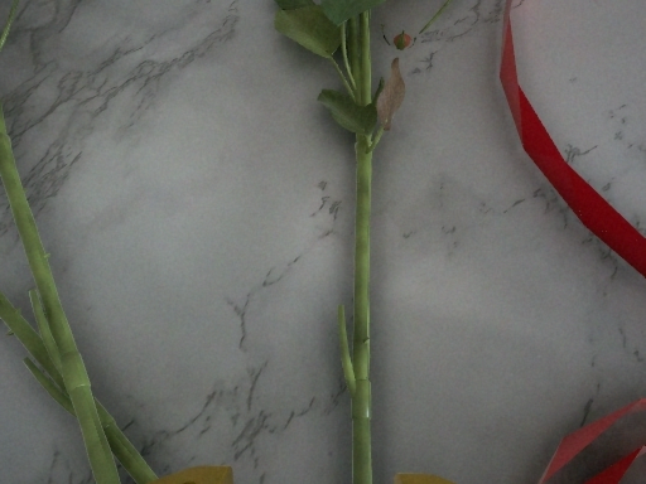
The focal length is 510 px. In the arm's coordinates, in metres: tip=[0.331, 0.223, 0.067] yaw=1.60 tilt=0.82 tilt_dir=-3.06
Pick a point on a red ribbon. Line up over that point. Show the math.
Red ribbon: pixel (578, 194)
Where the gripper would land: below the image
Gap right in the image ≈ 0.083 m
Gap up in the image ≈ 0.090 m
Image right, in the arm's axes = (cos(yaw), sin(yaw)) = (cos(1.60), sin(1.60)) = (-0.029, 1.000)
Image up, in the arm's axes = (-sin(yaw), cos(yaw)) = (-1.000, -0.029)
Move = gap right × image right + gap up × image up = 0.083 × (-0.029, 1.000) + 0.090 × (-1.000, -0.029) = (-0.092, 0.080) m
Goal = tip + move = (0.331, 0.223) + (-0.092, 0.080) = (0.239, 0.303) m
Distance to move = √((-0.092)² + 0.080²) = 0.122 m
Lined up already (within 0.02 m)? 0.122 ≥ 0.02, so no
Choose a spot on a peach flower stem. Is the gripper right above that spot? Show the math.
Peach flower stem: pixel (313, 34)
Where the gripper would land: below the image
Gap right in the image ≈ -0.006 m
Gap up in the image ≈ 0.166 m
Image right, in the arm's axes = (cos(yaw), sin(yaw)) = (cos(1.60), sin(1.60)) = (-0.029, 1.000)
Image up, in the arm's axes = (-sin(yaw), cos(yaw)) = (-1.000, -0.029)
Move = gap right × image right + gap up × image up = -0.006 × (-0.029, 1.000) + 0.166 × (-1.000, -0.029) = (-0.166, -0.011) m
Goal = tip + move = (0.331, 0.223) + (-0.166, -0.011) = (0.165, 0.212) m
Distance to move = √((-0.166)² + (-0.011)²) = 0.166 m
Lined up (within 0.02 m)? 0.166 ≥ 0.02, so no
